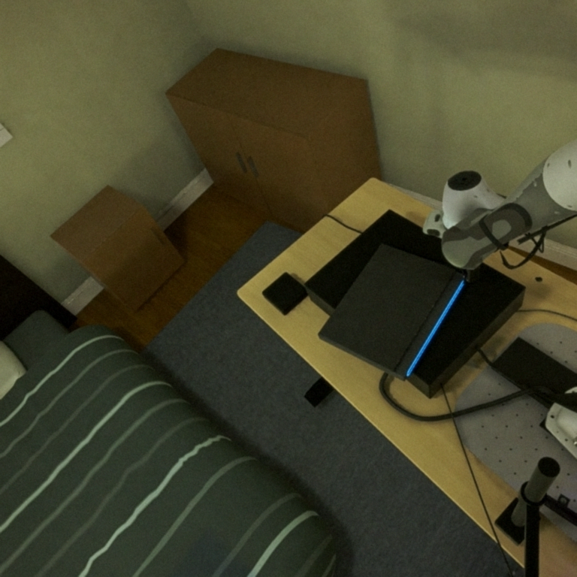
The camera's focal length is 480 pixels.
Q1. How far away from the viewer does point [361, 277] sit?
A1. 1.36 m.

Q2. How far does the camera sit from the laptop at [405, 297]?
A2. Close to 1.28 m.

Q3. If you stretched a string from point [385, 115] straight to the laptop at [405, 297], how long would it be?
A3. ~1.44 m

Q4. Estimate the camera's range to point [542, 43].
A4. 1.63 m, roughly.

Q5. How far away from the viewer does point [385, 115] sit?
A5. About 2.40 m from the camera.

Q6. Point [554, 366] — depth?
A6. Roughly 1.17 m.

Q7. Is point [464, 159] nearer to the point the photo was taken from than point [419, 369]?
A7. no

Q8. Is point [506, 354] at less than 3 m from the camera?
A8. yes

